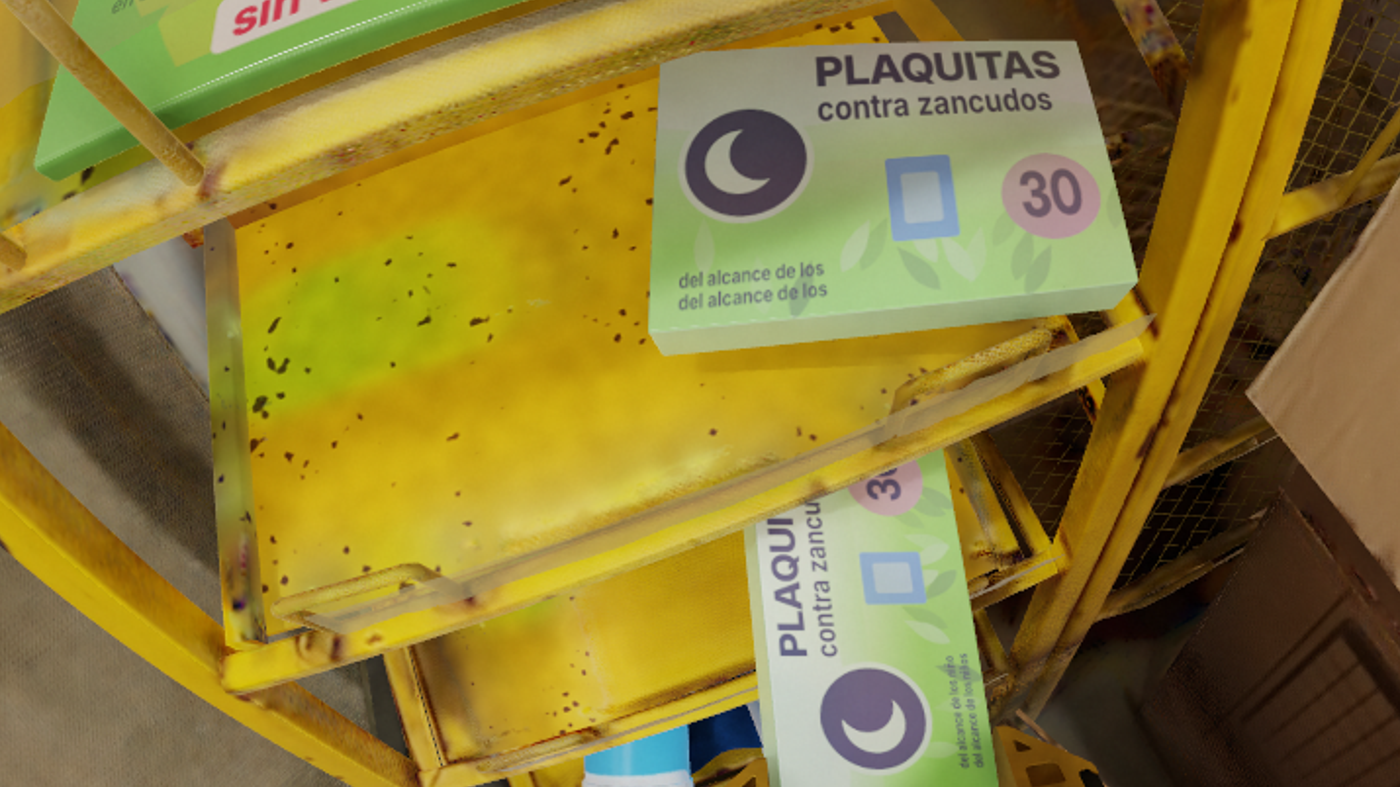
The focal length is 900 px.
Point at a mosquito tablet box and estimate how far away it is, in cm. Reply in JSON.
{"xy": [878, 179], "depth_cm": 24.0}
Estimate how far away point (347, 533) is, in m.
0.256
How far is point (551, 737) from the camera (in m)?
0.358
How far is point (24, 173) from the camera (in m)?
0.130
